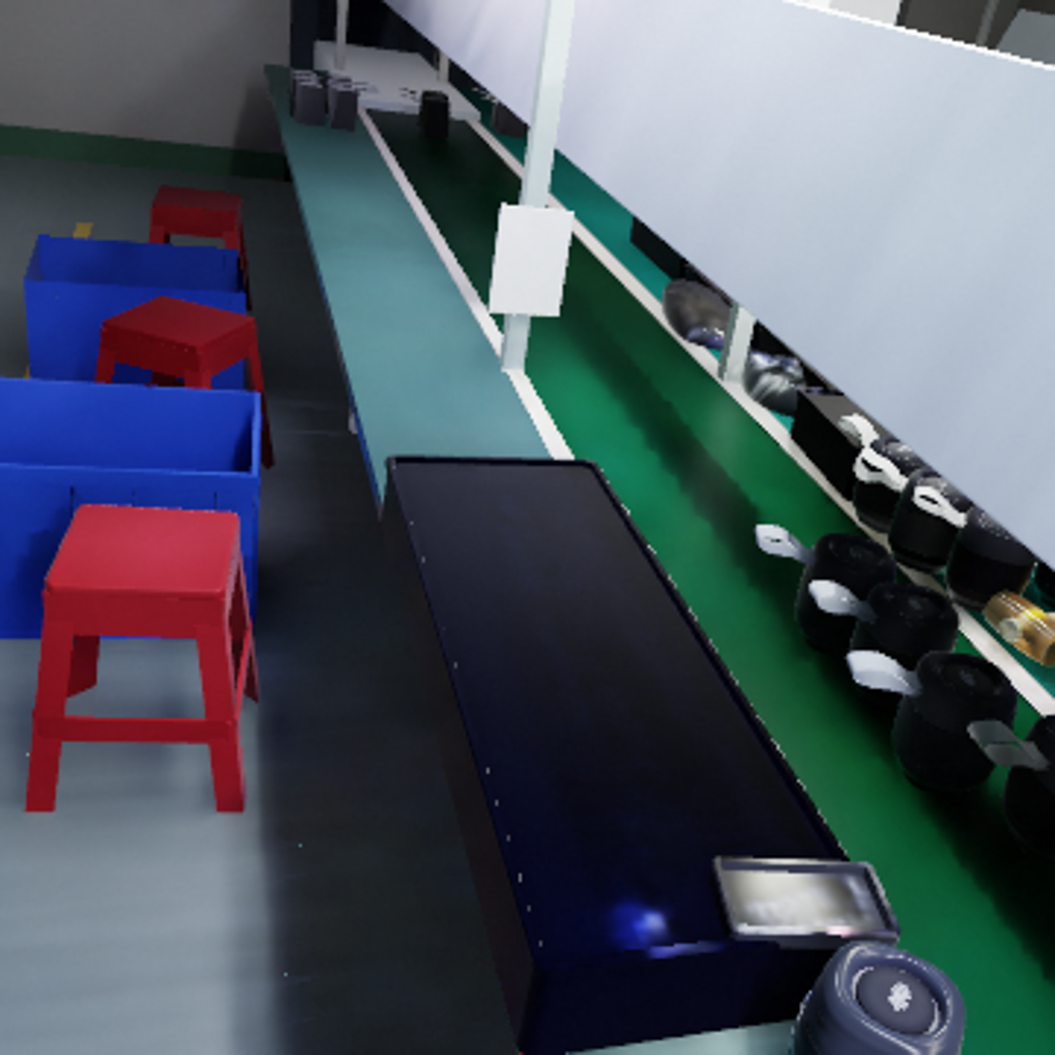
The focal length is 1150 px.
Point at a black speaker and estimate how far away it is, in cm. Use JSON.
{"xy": [939, 766], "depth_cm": 127.5}
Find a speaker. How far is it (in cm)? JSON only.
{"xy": [983, 567], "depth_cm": 165.5}
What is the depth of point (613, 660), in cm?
126.6
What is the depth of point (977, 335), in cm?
110.7
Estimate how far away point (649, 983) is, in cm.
91.8
